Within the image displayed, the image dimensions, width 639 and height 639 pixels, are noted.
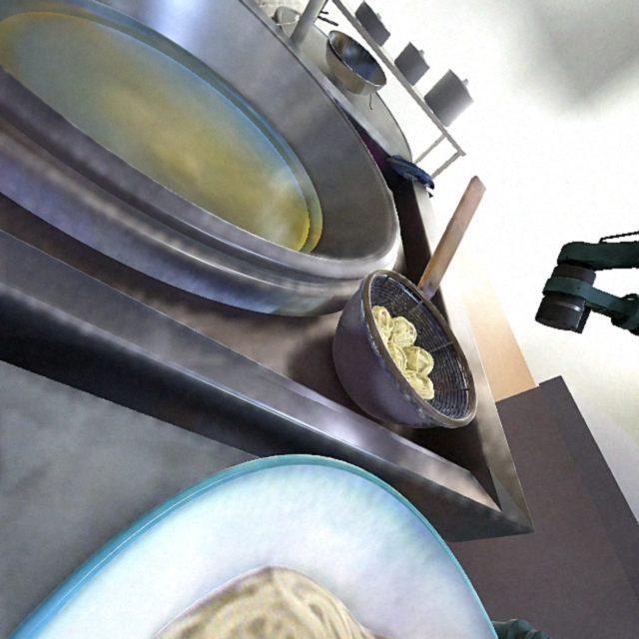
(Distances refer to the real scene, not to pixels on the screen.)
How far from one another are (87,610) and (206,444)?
11.6 cm

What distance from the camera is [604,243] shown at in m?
0.520

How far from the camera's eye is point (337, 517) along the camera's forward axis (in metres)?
0.171

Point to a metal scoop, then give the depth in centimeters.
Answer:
(352, 60), 108.3 centimeters

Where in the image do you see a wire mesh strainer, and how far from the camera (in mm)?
(426, 289), 428 mm

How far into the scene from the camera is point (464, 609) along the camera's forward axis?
0.179 metres

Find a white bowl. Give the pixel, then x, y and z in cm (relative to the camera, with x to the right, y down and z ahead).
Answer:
[350, 523], at (1.6, 10.5, 17.4)

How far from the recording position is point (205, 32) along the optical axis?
63.1 centimetres

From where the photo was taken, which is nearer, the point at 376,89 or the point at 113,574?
the point at 113,574

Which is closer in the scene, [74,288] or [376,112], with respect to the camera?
[74,288]

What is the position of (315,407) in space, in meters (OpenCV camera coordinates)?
(-0.003, 0.067, 0.256)

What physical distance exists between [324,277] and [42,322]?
0.231m

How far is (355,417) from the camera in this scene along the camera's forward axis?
0.293m

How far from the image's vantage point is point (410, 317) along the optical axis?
440mm

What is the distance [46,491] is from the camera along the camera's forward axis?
150mm

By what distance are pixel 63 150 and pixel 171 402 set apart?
173 millimetres

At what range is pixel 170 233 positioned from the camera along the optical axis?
0.827ft

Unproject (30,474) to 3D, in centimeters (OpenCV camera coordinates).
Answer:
(-12.8, 6.9, 14.9)

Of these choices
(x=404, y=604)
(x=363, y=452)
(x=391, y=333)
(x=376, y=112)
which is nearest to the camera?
(x=404, y=604)

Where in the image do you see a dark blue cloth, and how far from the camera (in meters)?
(416, 173), 0.890 meters

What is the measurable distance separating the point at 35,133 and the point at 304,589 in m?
0.298
